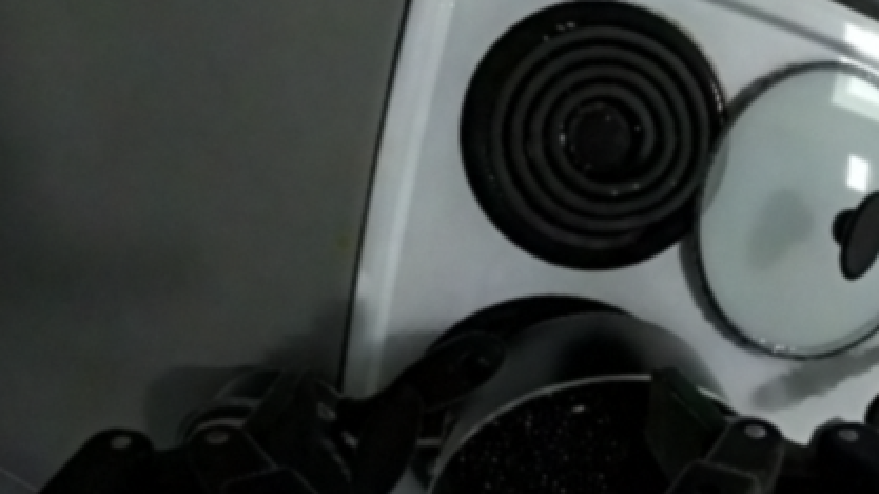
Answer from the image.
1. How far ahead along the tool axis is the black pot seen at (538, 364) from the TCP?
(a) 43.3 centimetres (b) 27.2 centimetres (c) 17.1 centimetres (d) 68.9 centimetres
c
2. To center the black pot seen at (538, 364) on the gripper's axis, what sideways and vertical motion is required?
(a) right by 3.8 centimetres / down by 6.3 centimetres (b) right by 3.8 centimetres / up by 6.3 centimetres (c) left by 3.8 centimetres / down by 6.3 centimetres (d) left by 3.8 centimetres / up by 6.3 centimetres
a
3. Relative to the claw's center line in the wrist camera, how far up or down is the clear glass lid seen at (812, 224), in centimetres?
up by 1.7 centimetres
